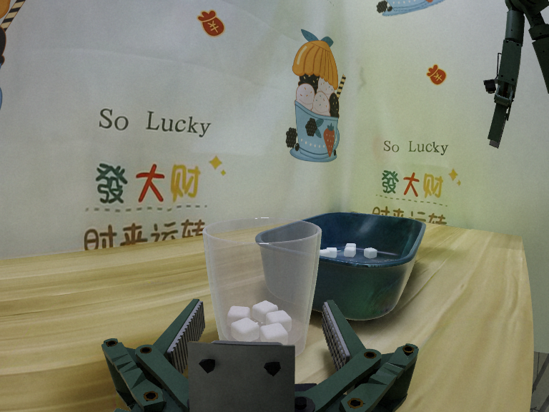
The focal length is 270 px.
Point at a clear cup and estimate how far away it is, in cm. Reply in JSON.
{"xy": [272, 251], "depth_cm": 14.6}
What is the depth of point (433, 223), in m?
0.659
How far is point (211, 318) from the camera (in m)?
0.232
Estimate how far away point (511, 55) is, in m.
0.325
